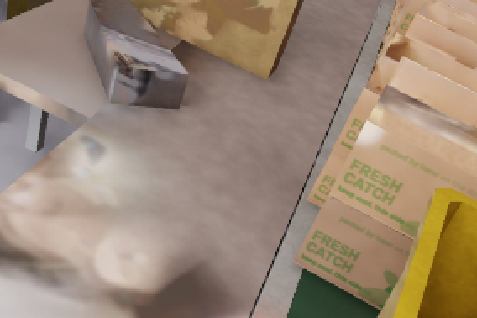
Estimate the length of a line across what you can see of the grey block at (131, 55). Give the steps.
Physical span ≈ 14.8 cm
Edge pixels: (100, 80), (158, 35)
Span in pixels = √((158 − 100)² + (80 − 35)²) = 73 px
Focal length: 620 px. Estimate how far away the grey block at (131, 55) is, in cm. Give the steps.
Distance from the camera = focal length × physical span / span in pixels = 620 × 14.8 / 73 = 125.7 cm
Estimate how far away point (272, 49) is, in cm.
138.2
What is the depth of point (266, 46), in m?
1.38
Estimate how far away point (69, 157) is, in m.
0.98
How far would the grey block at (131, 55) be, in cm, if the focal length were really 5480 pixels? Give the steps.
Distance from the camera = focal length × physical span / span in pixels = 5480 × 14.8 / 73 = 1111.0 cm
